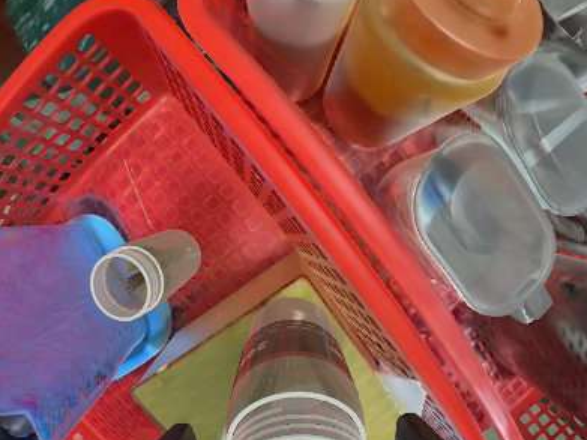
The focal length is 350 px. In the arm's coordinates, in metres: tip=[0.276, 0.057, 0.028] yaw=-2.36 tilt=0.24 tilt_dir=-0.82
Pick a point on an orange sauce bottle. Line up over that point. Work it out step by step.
Orange sauce bottle: pixel (383, 110)
Spot straight below the gripper: (290, 340)
Error right in the picture ~ 0.047 m
Error up in the picture ~ 0.108 m
Picture right, in the arm's axes = (cos(yaw), sin(yaw)) = (cos(-2.36), sin(-2.36)) = (-0.710, -0.704)
Picture up, in the arm's axes = (-sin(yaw), cos(yaw)) = (0.704, -0.710)
Move = error right * picture right + error up * picture up = 0.047 * (-0.710, -0.704) + 0.108 * (0.704, -0.710) = (0.043, -0.110) m
New position = tip + move = (0.276, 0.057) + (0.043, -0.110) = (0.319, -0.053) m
Length of the move = sqrt(0.043**2 + (-0.110)**2) = 0.118 m
Lined up already (within 0.02 m)? 0.118 >= 0.02, so no
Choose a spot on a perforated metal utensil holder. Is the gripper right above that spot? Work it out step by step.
Perforated metal utensil holder: pixel (581, 326)
Spot straight below the gripper: (290, 340)
Error right in the picture ~ 0.183 m
Error up in the picture ~ -0.010 m (measured parallel to the ground, though from here the point appears above the landing spot)
Picture right, in the arm's axes = (cos(yaw), sin(yaw)) = (cos(-2.36), sin(-2.36)) = (-0.710, -0.704)
Picture up, in the arm's axes = (-sin(yaw), cos(yaw)) = (0.704, -0.710)
Move = error right * picture right + error up * picture up = 0.183 * (-0.710, -0.704) + (-0.010) * (0.704, -0.710) = (-0.137, -0.122) m
New position = tip + move = (0.276, 0.057) + (-0.137, -0.122) = (0.139, -0.065) m
Length of the move = sqrt((-0.137)**2 + (-0.122)**2) = 0.183 m
Lined up (within 0.02 m)? 0.183 >= 0.02, so no
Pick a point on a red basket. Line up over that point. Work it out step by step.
Red basket: pixel (230, 24)
Spot straight below the gripper: (290, 340)
Error right in the picture ~ -0.030 m
Error up in the picture ~ 0.173 m
Picture right, in the arm's axes = (cos(yaw), sin(yaw)) = (cos(-2.36), sin(-2.36)) = (-0.710, -0.704)
Picture up, in the arm's axes = (-sin(yaw), cos(yaw)) = (0.704, -0.710)
Move = error right * picture right + error up * picture up = -0.030 * (-0.710, -0.704) + 0.173 * (0.704, -0.710) = (0.143, -0.102) m
New position = tip + move = (0.276, 0.057) + (0.143, -0.102) = (0.419, -0.045) m
Length of the move = sqrt(0.143**2 + (-0.102)**2) = 0.176 m
Lined up already (within 0.02 m)? 0.176 >= 0.02, so no
